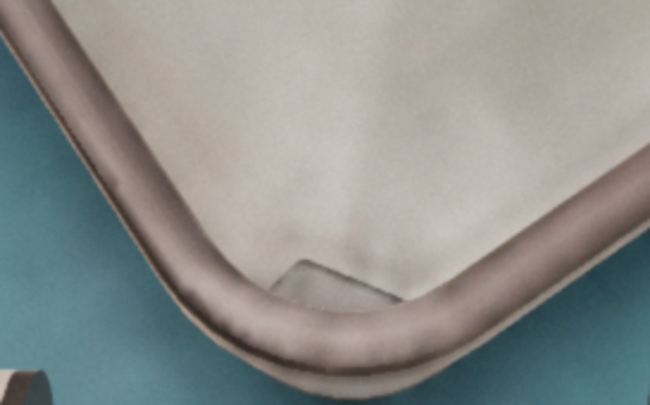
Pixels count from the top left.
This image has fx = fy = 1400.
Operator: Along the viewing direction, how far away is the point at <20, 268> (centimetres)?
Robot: 17.4 cm
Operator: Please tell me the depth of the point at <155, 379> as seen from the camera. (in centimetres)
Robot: 16.9 cm
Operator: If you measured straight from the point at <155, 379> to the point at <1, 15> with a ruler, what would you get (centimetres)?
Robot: 5.0 cm
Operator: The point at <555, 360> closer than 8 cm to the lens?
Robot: No
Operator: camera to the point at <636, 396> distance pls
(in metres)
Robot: 0.167 m
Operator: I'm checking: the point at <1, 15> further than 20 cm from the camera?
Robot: No
